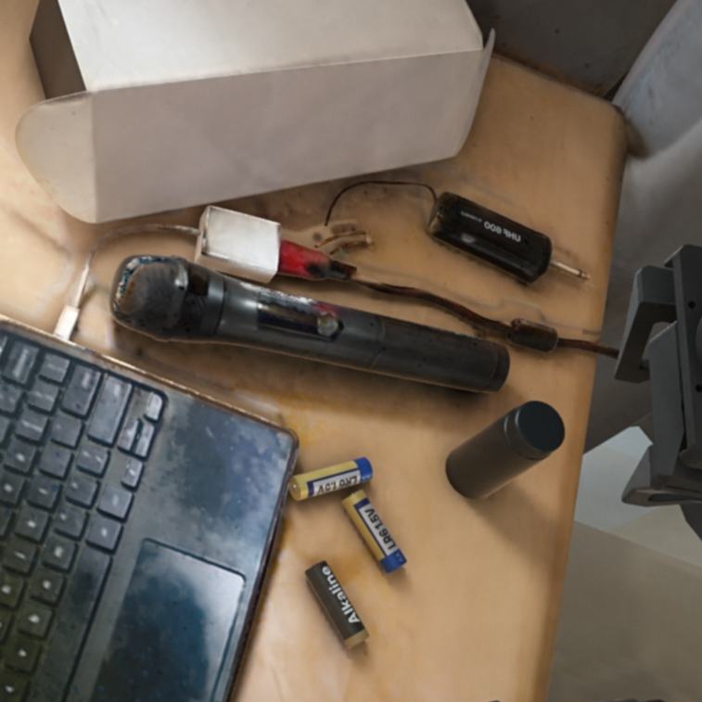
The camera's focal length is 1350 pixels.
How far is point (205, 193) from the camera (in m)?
0.824
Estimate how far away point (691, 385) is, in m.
0.573
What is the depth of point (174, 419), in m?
0.781
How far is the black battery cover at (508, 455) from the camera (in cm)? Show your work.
Real size ≈ 3.4 cm
Opposite edges: (488, 425), (521, 474)
Size in pixels = √((521 − 488)² + (474 − 425)²) = 59 px
Depth = focal length × real size ÷ size in pixels = 1350 × 3.4 ÷ 59 = 77.8 cm
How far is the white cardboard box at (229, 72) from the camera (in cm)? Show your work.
Real size ≈ 28.0 cm
Opposite edges: (42, 88), (492, 50)
Size in pixels = √((492 − 42)² + (88 − 50)²) = 452 px
Depth = focal length × real size ÷ size in pixels = 1350 × 28.0 ÷ 452 = 83.6 cm
